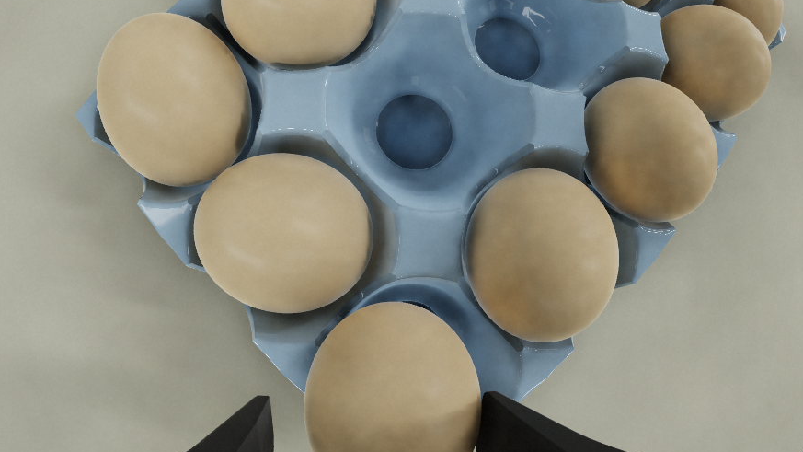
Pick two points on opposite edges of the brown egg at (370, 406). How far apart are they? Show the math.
Real size ≈ 3.7 cm
Edge pixels: (303, 406), (480, 406)
Size in the image = 480 - 303 = 177 px
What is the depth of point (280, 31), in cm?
9.7
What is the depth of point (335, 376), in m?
0.090
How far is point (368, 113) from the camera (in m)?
0.133
